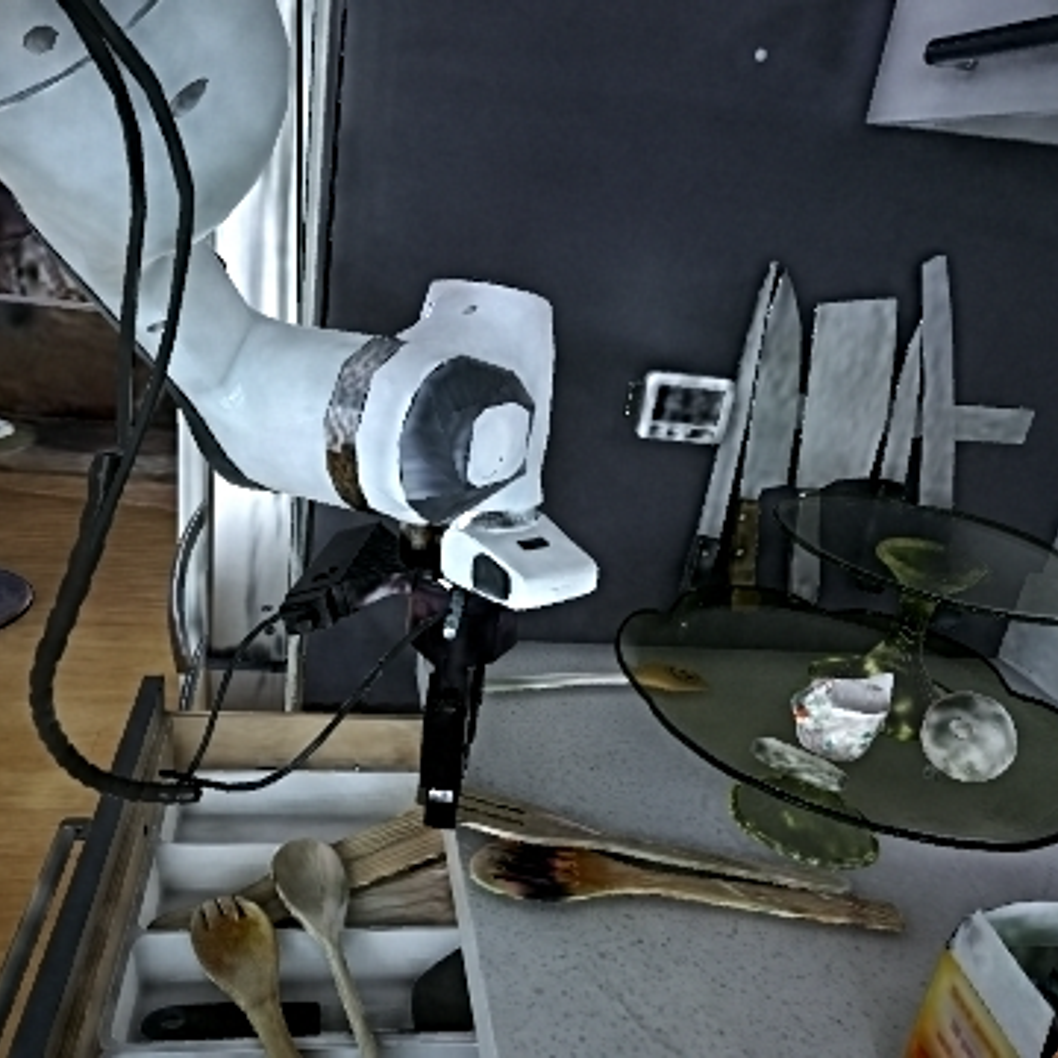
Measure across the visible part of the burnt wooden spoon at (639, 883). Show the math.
Physical span ≈ 28.6 cm
Endpoints: (470, 863), (901, 915)
Apparent span = √((901 − 470)² + (915 − 863)²) = 434 px
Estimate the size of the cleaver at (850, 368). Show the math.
Physical span ≈ 16.5 cm
Endpoints: (838, 478), (859, 300)
Apparent span = √((859 − 838)² + (478 − 300)²) = 179 px
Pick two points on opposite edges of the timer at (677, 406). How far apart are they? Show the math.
Physical span ≈ 8.6 cm
Endpoints: (638, 402), (731, 412)
Apparent span = √((731 − 638)² + (412 − 402)²) = 94 px
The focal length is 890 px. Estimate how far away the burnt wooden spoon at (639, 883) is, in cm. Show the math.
Distance = focal length × physical span / apparent span = 890 × 28.6 / 434 = 58.6 cm
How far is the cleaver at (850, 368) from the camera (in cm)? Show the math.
Distance = focal length × physical span / apparent span = 890 × 16.5 / 179 = 82.0 cm
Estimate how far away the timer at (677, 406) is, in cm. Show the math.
Distance = focal length × physical span / apparent span = 890 × 8.6 / 94 = 81.4 cm
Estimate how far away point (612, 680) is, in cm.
82.4
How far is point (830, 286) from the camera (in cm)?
78.8
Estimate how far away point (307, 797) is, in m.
0.847
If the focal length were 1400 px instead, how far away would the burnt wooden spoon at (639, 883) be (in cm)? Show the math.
Distance = focal length × physical span / apparent span = 1400 × 28.6 / 434 = 92.3 cm
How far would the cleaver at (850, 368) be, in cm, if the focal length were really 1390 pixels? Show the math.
Distance = focal length × physical span / apparent span = 1390 × 16.5 / 179 = 128.1 cm
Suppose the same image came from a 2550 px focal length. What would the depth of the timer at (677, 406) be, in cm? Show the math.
Distance = focal length × physical span / apparent span = 2550 × 8.6 / 94 = 233.3 cm
